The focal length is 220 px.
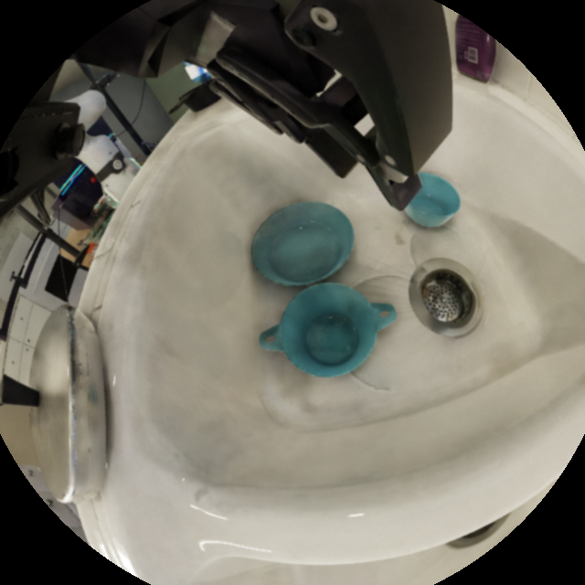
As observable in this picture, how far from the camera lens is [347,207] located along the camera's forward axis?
13.62 inches

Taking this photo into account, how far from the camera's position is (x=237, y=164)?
0.893 ft

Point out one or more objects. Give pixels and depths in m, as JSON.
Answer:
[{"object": "teal container", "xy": [348, 327], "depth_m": 0.265}, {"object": "teal dish", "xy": [305, 231], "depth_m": 0.346}]

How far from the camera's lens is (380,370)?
23.5cm

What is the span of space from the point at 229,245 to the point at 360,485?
265 millimetres

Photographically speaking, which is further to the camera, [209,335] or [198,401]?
[209,335]

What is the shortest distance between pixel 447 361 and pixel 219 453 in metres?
0.253

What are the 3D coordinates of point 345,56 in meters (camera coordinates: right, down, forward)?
(0.009, -0.043, 0.023)

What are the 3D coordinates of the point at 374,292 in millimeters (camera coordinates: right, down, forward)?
(107, 1, 278)

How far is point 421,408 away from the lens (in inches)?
7.33

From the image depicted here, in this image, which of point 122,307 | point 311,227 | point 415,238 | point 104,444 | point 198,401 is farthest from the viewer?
point 311,227

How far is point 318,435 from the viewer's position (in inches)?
7.40

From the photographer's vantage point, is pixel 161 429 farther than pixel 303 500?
Yes

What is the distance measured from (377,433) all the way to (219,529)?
0.138 meters

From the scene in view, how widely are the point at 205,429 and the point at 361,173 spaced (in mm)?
381

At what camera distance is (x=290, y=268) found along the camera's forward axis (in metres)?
0.323

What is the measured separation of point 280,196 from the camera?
13.46 inches

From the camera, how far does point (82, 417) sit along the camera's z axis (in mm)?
64
